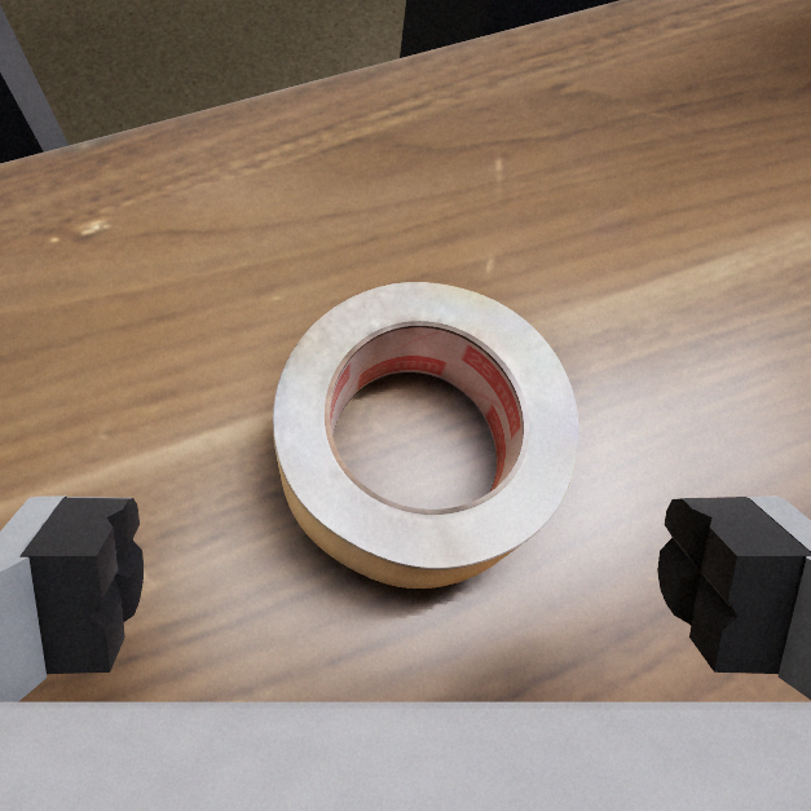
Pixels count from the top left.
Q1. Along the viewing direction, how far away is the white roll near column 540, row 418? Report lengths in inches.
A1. 5.9

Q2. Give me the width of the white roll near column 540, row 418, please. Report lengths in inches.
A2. 2.6

